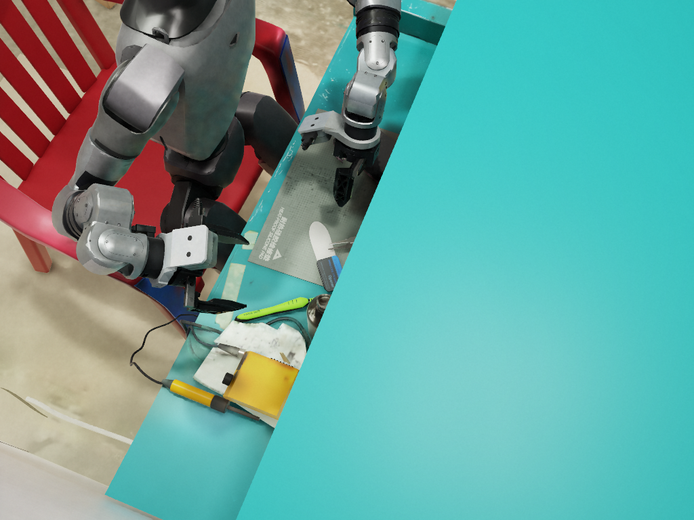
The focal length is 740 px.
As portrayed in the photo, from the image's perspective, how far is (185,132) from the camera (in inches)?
40.65

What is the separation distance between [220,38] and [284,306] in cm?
42.9

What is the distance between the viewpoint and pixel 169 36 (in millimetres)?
897

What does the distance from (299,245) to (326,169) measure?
150 millimetres

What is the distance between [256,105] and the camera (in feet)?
4.371

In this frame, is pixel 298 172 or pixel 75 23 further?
pixel 75 23

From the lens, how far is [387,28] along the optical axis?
104.7 centimetres

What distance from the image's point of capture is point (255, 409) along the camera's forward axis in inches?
43.31

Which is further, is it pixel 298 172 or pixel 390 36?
pixel 298 172

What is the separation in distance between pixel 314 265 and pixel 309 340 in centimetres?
13.1

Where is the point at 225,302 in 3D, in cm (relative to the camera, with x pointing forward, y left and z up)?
(91.9, 15.2, -5.3)

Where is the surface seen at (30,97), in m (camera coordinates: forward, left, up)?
(1.541, 0.663, 0.340)

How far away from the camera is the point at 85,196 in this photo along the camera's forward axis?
0.861 m

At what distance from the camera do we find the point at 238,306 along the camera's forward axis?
0.934 meters

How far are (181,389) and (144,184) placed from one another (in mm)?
629

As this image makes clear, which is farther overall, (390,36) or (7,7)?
(7,7)

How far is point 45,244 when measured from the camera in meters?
1.314

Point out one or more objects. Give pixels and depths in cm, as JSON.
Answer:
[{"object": "yellow soldering iron", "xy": [184, 387], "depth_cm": 111.6}, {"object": "yellow soldering station", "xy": [251, 376], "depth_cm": 109.1}]
